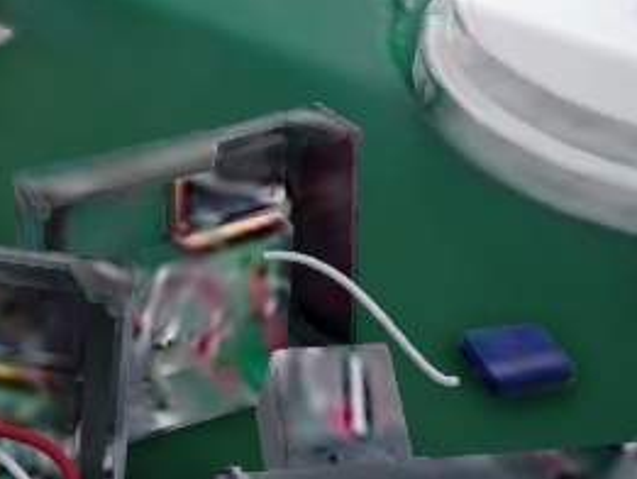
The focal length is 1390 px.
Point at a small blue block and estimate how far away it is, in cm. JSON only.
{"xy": [525, 353], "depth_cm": 41.1}
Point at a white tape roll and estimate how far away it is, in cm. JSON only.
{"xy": [613, 6], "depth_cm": 54.8}
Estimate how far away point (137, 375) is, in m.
0.396
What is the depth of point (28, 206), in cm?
34.1
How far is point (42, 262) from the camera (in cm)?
31.9
